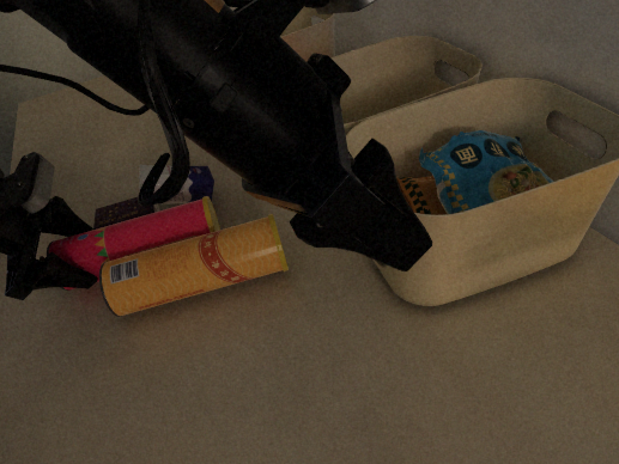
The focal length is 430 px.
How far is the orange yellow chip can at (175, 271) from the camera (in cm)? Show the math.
Physical span: about 20.0 cm
Edge pixels: (101, 292), (275, 243)
Span in pixels = sqrt((275 - 101)^2 + (292 - 243)^2) = 181 px
Distance from the camera = focal length * physical span / span in pixels = 430 * 20.0 / 181 = 47.5 cm
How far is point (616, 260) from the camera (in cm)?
45.6
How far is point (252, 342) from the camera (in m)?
0.462
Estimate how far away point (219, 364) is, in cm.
45.0
